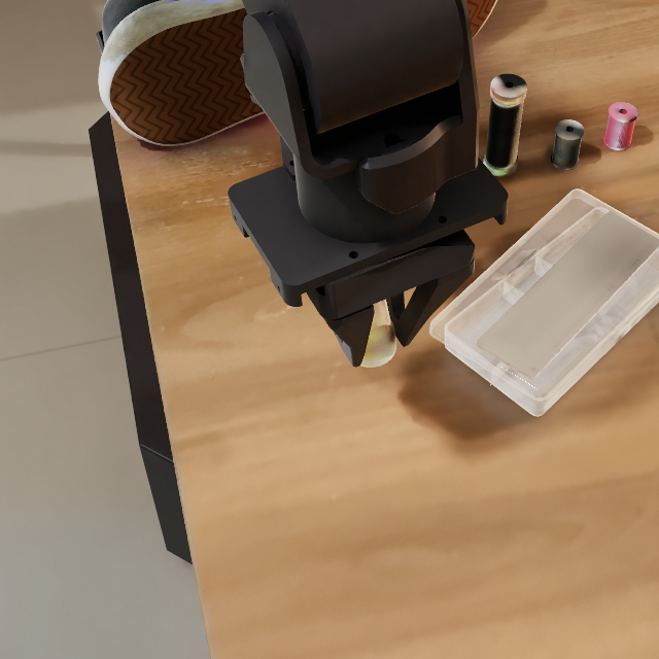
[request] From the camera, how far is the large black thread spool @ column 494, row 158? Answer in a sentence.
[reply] That's 0.750 meters.
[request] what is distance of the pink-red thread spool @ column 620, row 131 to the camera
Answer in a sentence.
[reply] It's roughly 0.759 meters from the lens.
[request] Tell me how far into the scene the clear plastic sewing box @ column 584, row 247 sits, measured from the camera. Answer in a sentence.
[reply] It's about 0.688 meters away.
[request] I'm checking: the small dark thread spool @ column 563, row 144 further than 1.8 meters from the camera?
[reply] No
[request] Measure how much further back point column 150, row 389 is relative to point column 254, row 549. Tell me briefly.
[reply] 0.705 meters, approximately.
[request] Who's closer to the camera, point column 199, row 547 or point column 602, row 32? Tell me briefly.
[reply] Closer: point column 199, row 547
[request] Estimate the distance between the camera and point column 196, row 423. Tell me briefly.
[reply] Estimated at 0.653 meters.
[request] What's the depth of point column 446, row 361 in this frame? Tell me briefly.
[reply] 0.673 meters.
